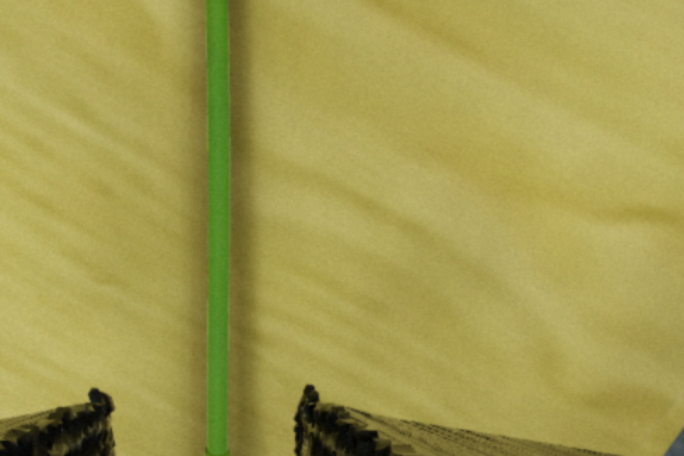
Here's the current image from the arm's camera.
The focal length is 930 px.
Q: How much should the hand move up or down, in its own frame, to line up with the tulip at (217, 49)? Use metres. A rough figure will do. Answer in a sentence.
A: The TCP, moving up or down in gripper coordinates to center on the tulip at (217, 49), needs to go 0.06 metres up.
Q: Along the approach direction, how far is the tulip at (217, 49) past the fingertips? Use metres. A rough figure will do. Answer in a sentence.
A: Depth-wise, along the approach, the tulip at (217, 49) lies in front of the fingers by 0.08 metres.
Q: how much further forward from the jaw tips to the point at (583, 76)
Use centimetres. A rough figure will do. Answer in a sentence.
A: The fingertips would come level with the point at (583, 76) after a forward move of 9 centimetres.
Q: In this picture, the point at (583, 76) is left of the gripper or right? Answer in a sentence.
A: For alignment with the point at (583, 76), the direction of travel is right.
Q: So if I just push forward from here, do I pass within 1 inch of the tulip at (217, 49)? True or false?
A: False.
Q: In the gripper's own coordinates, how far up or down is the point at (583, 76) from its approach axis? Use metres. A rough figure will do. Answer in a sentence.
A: The up/down offset of the point at (583, 76) from the tool axis, in the tool frame, is 0.05 metres up.
